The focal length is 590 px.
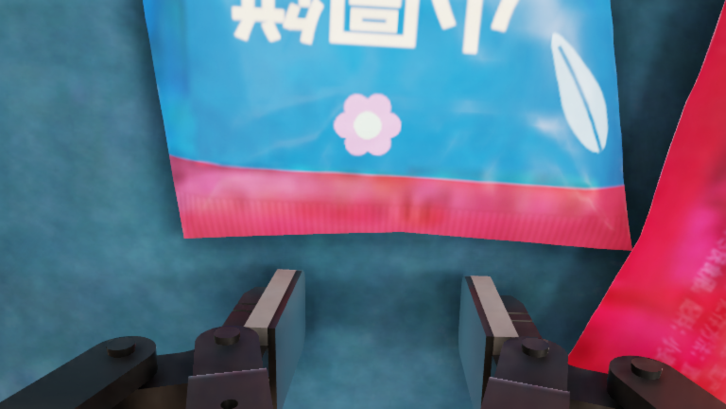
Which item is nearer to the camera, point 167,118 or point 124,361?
point 124,361

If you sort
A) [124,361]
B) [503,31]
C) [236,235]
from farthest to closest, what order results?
[236,235] > [503,31] > [124,361]

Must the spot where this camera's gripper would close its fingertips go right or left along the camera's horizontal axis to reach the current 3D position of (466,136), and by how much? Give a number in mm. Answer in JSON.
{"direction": "right", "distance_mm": 19}

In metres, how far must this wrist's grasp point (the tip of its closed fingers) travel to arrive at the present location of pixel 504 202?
0.043

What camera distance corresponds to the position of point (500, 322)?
0.126 metres

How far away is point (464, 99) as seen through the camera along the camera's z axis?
0.437ft

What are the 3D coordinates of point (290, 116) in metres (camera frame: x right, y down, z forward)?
(-0.017, -0.020, 0.136)

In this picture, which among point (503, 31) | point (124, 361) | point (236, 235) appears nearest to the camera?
point (124, 361)

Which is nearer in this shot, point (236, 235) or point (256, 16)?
point (256, 16)

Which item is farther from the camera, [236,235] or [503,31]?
[236,235]

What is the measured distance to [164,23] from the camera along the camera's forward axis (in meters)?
0.138

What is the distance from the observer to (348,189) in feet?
0.469

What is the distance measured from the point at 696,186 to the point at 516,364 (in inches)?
2.23

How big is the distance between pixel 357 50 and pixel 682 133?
7.3cm

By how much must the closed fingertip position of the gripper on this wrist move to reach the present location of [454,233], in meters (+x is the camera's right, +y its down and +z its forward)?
(0.018, -0.021, -0.003)

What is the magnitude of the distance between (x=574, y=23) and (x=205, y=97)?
84mm

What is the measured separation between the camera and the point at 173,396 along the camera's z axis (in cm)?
10.8

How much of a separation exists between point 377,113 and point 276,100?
2.3 centimetres

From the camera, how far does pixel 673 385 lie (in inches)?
3.97

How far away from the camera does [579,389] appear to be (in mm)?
108

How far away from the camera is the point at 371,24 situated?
0.129 metres

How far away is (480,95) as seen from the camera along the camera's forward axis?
0.436 ft

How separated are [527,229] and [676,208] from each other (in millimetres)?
34

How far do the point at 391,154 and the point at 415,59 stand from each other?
22mm

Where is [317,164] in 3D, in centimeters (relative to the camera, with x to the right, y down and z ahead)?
(-1.1, -0.9, 13.9)

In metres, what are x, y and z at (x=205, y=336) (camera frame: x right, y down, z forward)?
(-0.031, 0.026, 0.115)
